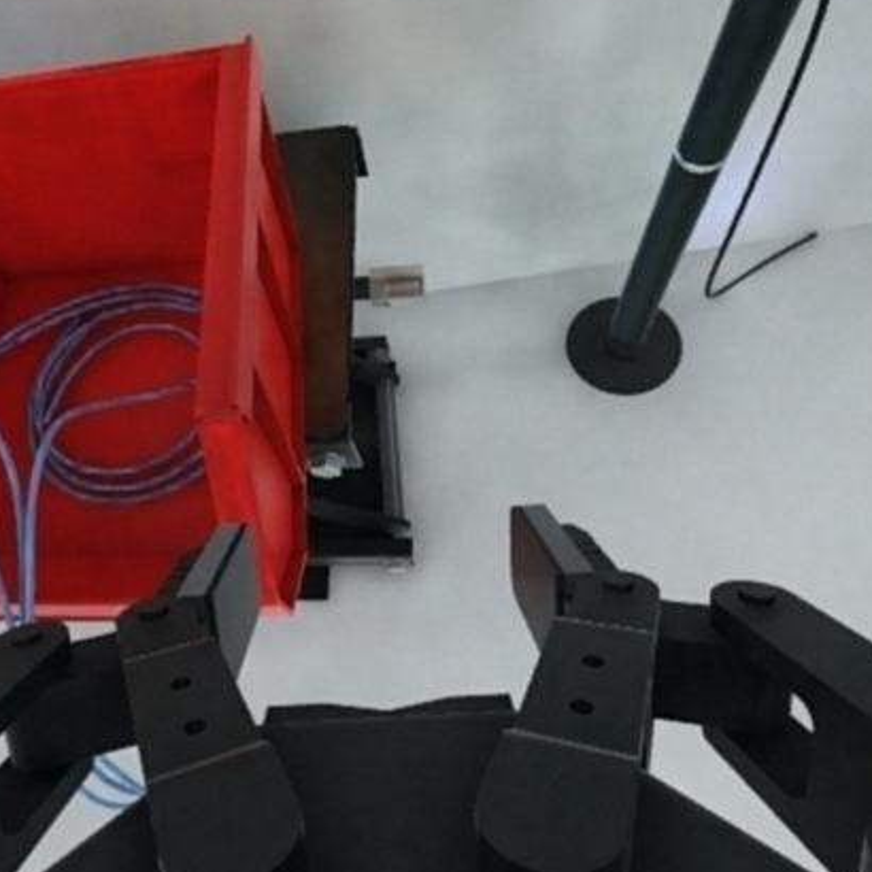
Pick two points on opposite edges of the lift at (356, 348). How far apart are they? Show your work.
Real span ≈ 34.9 cm
Edge pixels: (345, 125), (368, 565)
Span in pixels = √((368 - 345)² + (565 - 125)²) = 441 px
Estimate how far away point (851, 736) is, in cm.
7.8
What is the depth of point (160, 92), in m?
0.30
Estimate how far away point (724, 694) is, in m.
0.10
